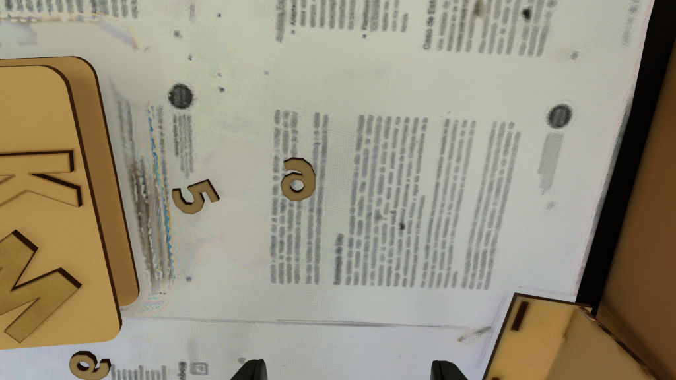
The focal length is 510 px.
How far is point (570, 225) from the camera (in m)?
0.205
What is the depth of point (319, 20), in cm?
17.3
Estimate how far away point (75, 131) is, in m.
0.158
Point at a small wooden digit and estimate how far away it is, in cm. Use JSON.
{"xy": [80, 369], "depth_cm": 21.8}
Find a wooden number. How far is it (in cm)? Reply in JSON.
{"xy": [201, 185], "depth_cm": 19.0}
